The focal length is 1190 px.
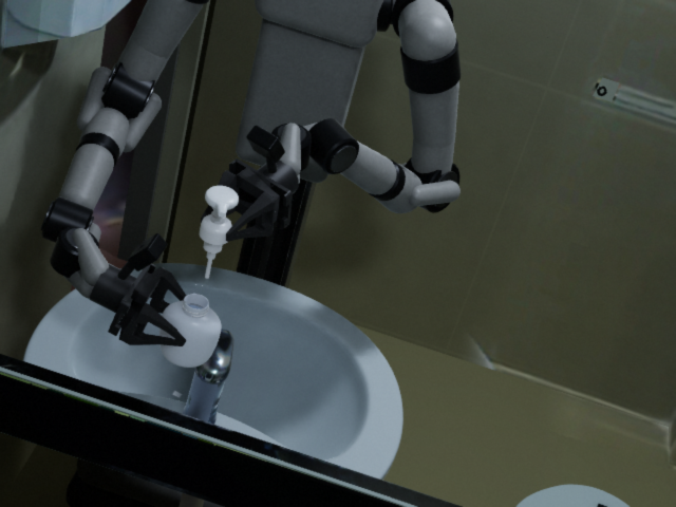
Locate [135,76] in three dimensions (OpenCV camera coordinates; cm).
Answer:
(-31.5, -27.6, 186.2)

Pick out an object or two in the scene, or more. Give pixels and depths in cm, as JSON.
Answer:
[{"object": "white pump", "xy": [208, 232], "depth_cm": 158.0}, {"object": "chrome tap", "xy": [206, 395], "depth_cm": 174.9}, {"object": "white soap bottle", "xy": [194, 353], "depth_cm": 165.6}, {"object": "wall dispenser", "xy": [29, 14], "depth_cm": 162.7}]

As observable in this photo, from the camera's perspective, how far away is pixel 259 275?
92.15 inches

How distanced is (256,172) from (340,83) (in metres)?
0.376

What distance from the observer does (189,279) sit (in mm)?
2059

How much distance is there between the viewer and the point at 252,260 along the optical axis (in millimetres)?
2343

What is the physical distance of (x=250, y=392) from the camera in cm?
205.6

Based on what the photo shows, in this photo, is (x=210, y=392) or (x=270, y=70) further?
(x=270, y=70)

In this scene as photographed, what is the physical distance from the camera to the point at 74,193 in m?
1.733

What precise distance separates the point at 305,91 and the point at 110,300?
533 mm

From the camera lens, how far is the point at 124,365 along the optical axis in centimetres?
199.1

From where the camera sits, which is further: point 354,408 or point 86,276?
point 354,408

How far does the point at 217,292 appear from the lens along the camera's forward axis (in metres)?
2.061

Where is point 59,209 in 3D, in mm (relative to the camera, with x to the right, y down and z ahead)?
(-395, -62, 1694)

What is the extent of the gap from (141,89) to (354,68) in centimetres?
34.4

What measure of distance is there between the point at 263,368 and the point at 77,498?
1.892 ft

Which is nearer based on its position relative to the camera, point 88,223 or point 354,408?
point 88,223

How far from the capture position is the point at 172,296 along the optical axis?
2051 mm
